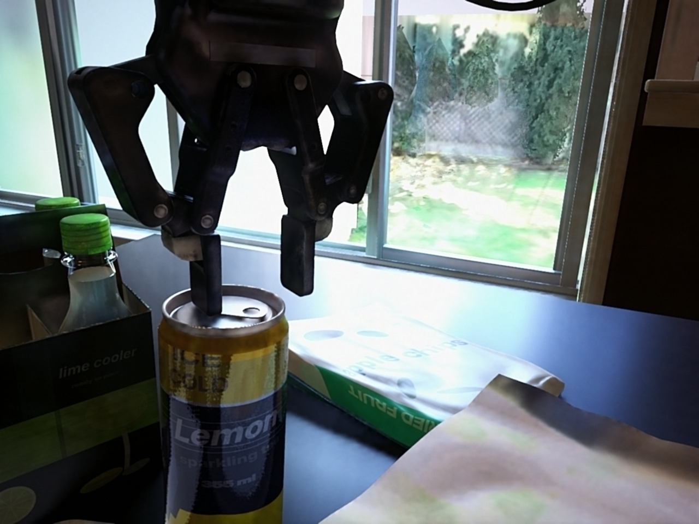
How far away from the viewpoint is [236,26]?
21.0 cm

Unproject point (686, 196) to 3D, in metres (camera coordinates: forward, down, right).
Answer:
(1.045, -0.125, 0.640)

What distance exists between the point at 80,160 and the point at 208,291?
174.3 cm

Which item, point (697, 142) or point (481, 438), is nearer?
point (481, 438)

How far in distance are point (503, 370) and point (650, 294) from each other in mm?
834

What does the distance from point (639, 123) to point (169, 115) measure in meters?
1.181

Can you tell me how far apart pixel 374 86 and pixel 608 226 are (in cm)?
98.1

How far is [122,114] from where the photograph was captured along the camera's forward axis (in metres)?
0.192

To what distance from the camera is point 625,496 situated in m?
0.226

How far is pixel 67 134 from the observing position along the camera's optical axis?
1748 millimetres

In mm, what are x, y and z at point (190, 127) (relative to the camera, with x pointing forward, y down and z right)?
(225, -55, -65)

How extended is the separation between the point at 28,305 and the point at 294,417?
19.5 cm

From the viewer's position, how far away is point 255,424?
0.239 m

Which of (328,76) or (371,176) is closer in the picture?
(328,76)

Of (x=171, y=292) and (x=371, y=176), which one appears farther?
(x=371, y=176)

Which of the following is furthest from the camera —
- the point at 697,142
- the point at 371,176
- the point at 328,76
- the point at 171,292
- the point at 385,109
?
the point at 371,176

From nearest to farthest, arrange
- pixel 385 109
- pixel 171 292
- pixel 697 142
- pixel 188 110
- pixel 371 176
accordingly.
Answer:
pixel 188 110 < pixel 385 109 < pixel 171 292 < pixel 697 142 < pixel 371 176

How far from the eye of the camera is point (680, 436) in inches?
15.82

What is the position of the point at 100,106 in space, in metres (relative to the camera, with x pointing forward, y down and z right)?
(0.187, -0.053, -0.085)

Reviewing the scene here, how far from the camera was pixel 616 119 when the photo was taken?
3.424 feet

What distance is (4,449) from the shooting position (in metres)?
0.288

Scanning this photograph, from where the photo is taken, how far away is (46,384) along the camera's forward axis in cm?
29.3

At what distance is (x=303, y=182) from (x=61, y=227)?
150 mm
